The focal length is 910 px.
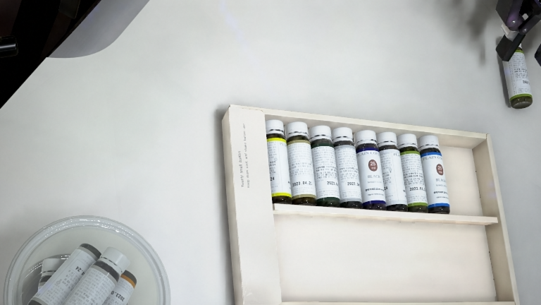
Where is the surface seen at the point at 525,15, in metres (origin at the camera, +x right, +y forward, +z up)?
(0.294, 1.048, 0.157)

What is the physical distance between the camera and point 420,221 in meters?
0.875

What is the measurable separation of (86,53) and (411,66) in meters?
0.343

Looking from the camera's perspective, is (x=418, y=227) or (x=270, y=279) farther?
(x=418, y=227)

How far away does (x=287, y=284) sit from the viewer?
803mm

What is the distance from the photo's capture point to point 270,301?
29.99 inches

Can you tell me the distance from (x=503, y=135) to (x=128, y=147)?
1.353ft

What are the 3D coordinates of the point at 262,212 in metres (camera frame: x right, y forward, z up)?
(-0.007, 0.788, -0.052)

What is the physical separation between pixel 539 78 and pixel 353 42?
0.778 ft

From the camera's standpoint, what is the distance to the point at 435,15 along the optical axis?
3.256ft

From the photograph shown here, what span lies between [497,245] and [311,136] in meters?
0.217

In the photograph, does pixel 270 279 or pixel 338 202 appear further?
pixel 338 202

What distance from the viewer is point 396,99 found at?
3.046 ft

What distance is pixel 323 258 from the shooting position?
32.54 inches

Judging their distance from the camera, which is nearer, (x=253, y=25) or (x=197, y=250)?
(x=197, y=250)

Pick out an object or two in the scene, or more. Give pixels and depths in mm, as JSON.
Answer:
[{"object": "bottle", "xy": [513, 67], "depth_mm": 983}]

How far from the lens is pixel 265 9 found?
90.4cm

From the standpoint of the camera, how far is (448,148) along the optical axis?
930 mm
